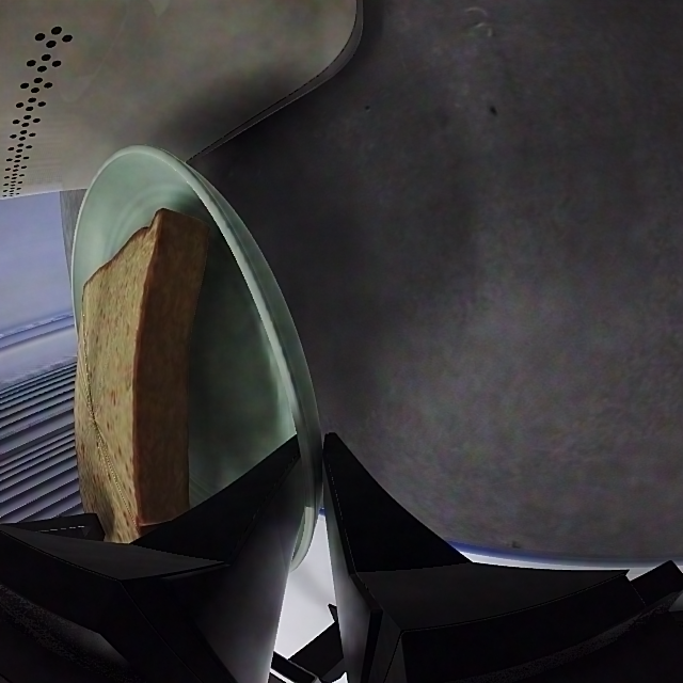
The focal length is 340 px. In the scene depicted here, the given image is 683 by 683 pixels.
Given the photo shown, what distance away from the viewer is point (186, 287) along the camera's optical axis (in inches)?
3.71

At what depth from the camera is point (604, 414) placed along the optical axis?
128 mm

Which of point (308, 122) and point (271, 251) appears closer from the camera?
point (308, 122)

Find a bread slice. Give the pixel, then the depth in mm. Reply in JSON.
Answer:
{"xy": [149, 288], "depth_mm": 85}

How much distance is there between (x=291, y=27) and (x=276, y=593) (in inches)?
7.24

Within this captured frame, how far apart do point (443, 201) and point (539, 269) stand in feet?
0.178

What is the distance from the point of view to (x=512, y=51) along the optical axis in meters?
0.103

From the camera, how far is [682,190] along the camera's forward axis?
0.082m

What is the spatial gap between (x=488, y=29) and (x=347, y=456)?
0.189 m

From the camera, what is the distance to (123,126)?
12.3 cm

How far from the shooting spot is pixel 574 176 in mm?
110

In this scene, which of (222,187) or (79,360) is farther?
(222,187)

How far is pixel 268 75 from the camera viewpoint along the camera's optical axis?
12.2 cm

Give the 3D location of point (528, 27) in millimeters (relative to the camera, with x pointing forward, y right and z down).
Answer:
(93, 86, -144)

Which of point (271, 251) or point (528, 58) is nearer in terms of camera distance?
point (528, 58)

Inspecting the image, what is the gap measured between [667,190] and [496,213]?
0.083m

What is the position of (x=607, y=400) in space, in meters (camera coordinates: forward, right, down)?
(0.126, 0.125, 0.028)

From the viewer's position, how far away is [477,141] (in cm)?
12.9
